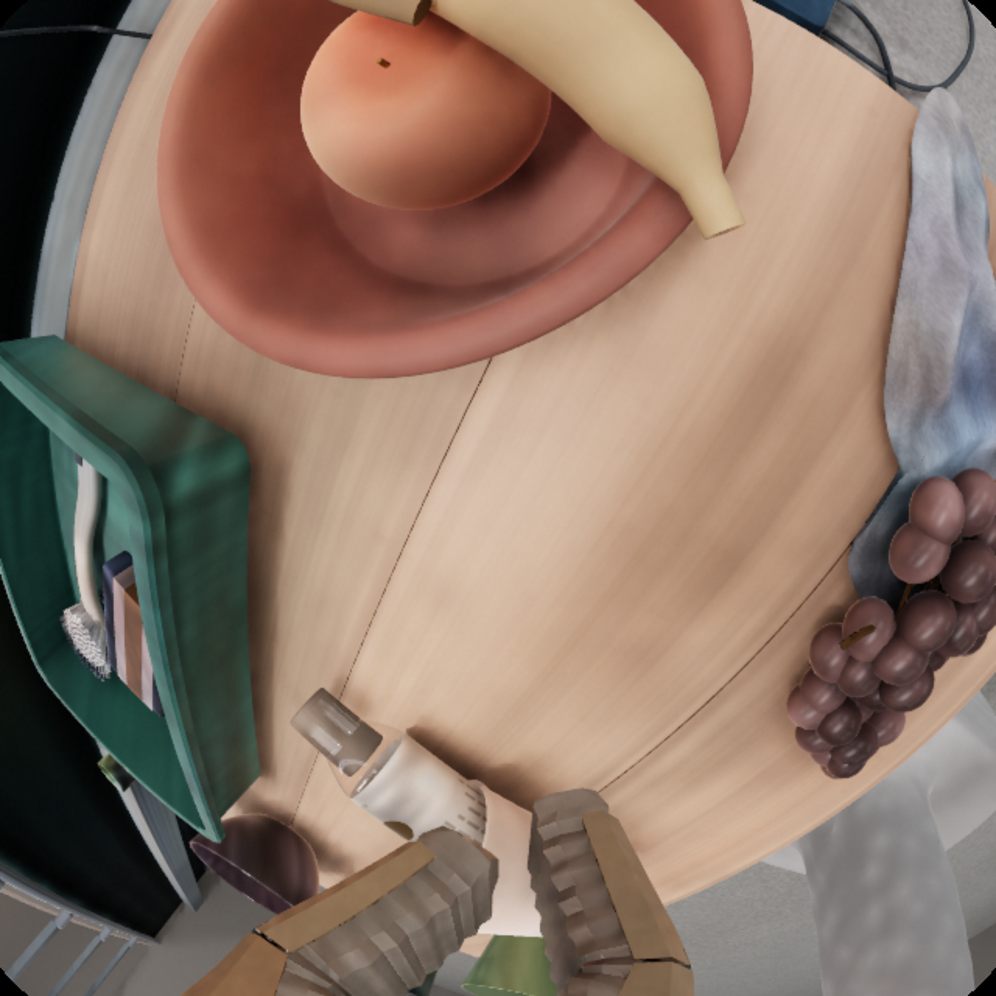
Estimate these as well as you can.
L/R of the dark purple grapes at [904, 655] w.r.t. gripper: right
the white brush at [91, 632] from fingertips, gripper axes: left: 13.1 in, down: 3.2 in and forward: 6.1 in
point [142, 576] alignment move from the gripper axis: left: 5.3 in and up: 1.4 in
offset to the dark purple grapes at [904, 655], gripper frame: right: 5.5 in, up: 0.7 in and forward: 0.9 in
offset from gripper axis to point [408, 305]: left: 1.1 in and up: 4.7 in
